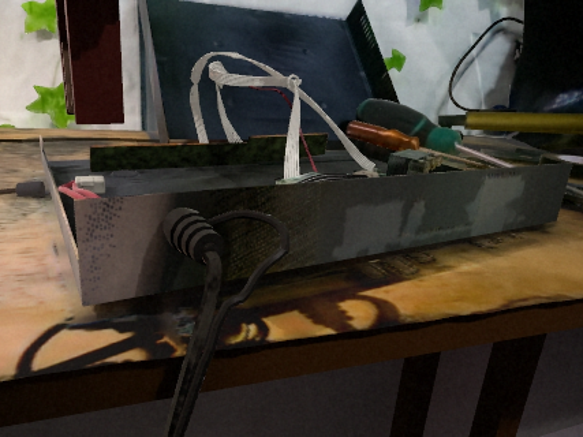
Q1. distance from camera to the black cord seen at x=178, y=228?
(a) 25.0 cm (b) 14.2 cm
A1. b

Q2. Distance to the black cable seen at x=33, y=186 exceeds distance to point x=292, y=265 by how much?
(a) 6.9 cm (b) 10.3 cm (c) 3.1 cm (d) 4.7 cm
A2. a

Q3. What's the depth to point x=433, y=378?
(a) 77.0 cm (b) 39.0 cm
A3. a

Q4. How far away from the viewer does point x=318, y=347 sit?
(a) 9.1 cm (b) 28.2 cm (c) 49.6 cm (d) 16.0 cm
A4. d

